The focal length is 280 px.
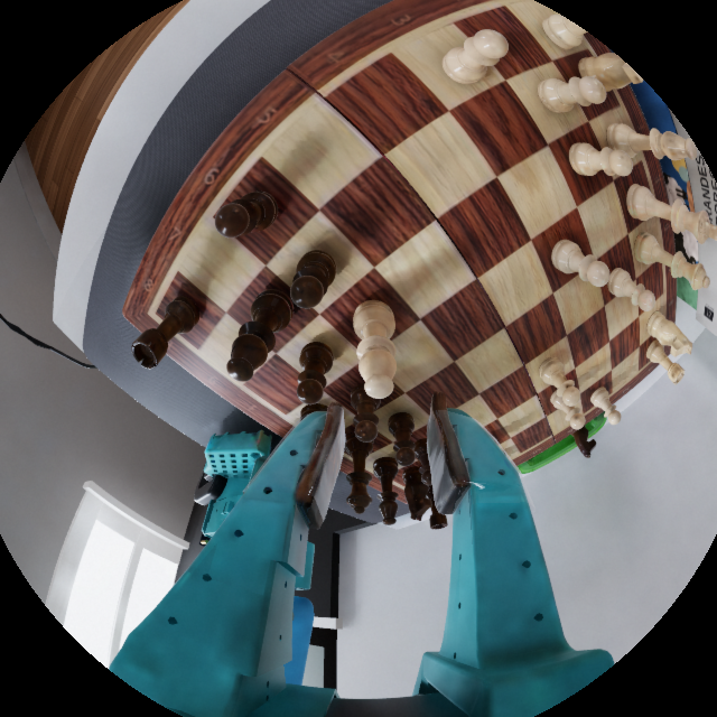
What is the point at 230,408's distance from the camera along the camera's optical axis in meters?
0.189

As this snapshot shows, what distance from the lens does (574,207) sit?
0.080 metres

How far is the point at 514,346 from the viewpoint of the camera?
123 mm

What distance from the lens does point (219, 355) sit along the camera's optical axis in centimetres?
12.6

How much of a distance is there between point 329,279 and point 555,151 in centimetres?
10.7

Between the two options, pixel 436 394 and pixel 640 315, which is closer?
pixel 436 394

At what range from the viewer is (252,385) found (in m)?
0.138

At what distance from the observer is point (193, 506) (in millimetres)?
1033

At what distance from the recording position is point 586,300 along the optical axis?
0.105 m

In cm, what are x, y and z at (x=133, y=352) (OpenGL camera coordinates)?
(-8.7, 0.2, -8.1)

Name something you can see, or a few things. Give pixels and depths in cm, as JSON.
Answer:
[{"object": "black pawn", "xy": [304, 296], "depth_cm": 7.7}, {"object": "white pawn", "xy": [598, 396], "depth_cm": 13.9}, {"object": "dark brown rook", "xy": [176, 315], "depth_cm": 9.9}]

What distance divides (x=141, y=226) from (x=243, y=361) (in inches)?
4.72

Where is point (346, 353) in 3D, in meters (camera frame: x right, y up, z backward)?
(-0.005, 0.002, -0.125)

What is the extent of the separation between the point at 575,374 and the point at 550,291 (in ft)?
0.225

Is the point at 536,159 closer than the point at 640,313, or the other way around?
the point at 536,159

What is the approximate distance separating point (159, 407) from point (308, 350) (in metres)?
0.174

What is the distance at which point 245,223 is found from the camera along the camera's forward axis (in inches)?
2.62

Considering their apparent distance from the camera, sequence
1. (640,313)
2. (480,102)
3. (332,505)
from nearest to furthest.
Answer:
(480,102) < (640,313) < (332,505)
